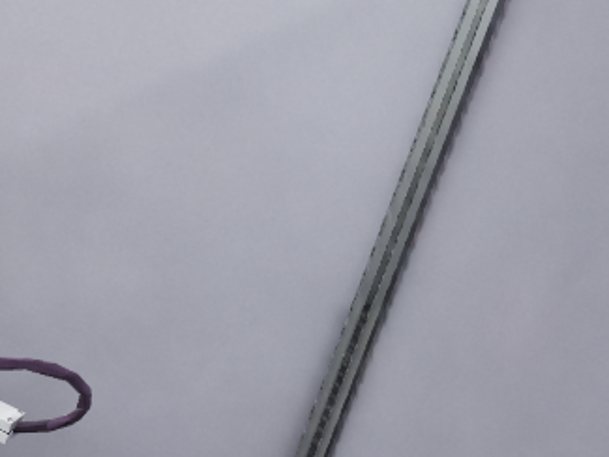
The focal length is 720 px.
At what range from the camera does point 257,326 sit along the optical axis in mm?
899

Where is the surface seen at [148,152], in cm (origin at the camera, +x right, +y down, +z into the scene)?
(-19.3, -9.4, 87.5)

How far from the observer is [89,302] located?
89.2 cm

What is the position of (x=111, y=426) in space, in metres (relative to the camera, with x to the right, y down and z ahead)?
(-0.246, 0.249, 0.909)

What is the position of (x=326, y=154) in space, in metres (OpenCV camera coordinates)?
(0.025, -0.091, 0.880)

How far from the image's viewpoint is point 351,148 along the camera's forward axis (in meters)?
0.880

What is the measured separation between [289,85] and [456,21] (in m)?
0.212

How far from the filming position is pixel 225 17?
2.822ft

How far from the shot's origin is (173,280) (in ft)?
2.925

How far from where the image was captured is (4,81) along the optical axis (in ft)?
2.828

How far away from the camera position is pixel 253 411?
0.910 metres

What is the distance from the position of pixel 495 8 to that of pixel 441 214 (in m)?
0.269

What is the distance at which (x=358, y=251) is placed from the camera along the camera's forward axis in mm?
892

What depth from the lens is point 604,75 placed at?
490 millimetres

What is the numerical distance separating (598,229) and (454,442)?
0.615 feet
